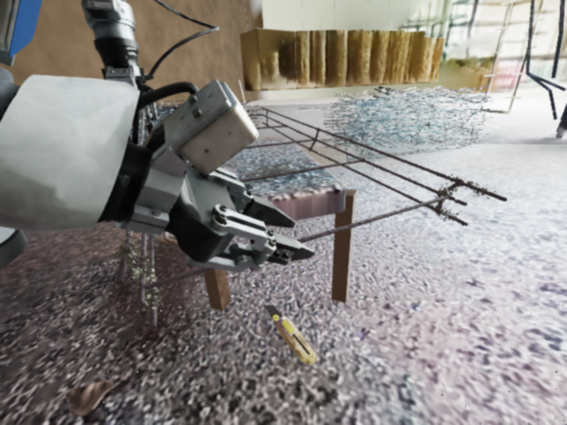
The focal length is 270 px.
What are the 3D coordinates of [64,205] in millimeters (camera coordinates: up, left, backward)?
(3, 101, -122)

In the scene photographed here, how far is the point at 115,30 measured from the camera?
44.6 cm

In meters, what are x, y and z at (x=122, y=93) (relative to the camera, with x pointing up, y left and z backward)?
(0.067, 0.091, -0.150)

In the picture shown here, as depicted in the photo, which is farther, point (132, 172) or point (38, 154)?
point (132, 172)

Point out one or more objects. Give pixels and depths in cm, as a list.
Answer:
- yellow utility knife (290,330): 43.5 cm
- small brown scrap (84,397): 36.5 cm

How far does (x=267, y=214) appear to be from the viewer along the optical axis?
25.6cm

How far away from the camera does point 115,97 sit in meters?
0.14

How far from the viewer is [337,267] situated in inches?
19.01

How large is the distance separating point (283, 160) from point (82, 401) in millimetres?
482

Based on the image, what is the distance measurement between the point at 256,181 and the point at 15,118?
31.8 centimetres

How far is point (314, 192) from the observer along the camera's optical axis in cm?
36.6

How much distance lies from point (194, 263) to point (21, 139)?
9.9cm

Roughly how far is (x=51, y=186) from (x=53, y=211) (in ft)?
0.04

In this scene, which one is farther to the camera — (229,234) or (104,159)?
(229,234)

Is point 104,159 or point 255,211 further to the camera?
point 255,211

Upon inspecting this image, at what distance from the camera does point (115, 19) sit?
425mm

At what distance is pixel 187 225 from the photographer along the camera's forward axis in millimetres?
159

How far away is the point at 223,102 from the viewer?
0.446ft
